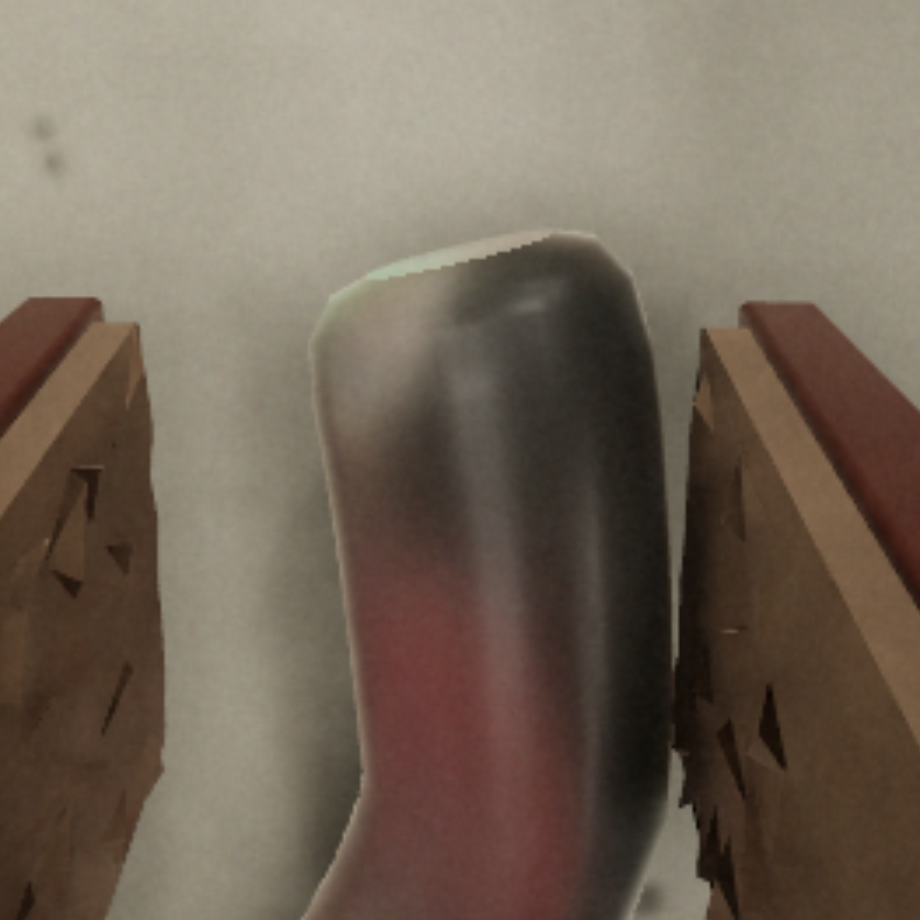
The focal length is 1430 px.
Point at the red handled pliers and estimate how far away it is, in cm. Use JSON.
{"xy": [557, 561], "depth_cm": 6.1}
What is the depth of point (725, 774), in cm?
5.5
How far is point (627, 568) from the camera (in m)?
0.062
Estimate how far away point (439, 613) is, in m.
0.062
